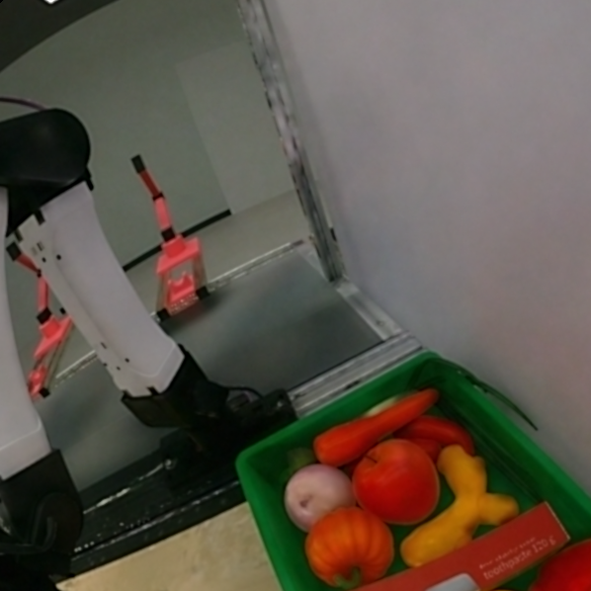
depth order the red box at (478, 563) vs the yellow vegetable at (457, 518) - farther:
the yellow vegetable
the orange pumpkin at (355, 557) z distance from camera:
0.210 m
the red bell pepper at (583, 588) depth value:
0.101 m
